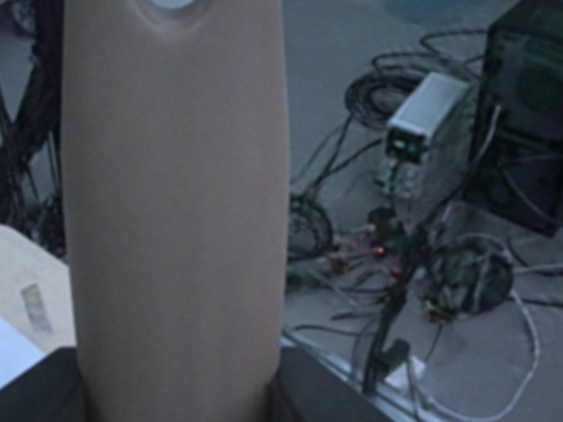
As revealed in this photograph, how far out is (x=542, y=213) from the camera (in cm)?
161.4

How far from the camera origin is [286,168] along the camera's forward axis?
0.332 ft

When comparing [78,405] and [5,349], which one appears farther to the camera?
[5,349]

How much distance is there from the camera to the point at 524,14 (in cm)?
160.0

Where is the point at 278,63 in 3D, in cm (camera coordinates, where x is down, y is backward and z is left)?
(-1.5, -9.7, 0.0)

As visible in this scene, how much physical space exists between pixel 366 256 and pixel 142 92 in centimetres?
154.7

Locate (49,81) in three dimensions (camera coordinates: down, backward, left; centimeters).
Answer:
(-19.7, -146.4, 35.2)

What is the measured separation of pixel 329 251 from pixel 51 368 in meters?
1.53

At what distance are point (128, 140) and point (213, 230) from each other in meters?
0.01

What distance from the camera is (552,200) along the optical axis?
65.54 inches

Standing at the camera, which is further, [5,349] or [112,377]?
[5,349]

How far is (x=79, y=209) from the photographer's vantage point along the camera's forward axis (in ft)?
0.32

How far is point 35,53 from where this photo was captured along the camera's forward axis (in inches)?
56.50

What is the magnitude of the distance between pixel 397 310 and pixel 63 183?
1432mm

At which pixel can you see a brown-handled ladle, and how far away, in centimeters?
(173,192), 9.5 centimeters

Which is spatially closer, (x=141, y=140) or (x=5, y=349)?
(x=141, y=140)

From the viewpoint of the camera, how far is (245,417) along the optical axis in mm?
106

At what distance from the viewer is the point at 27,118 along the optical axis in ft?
4.83
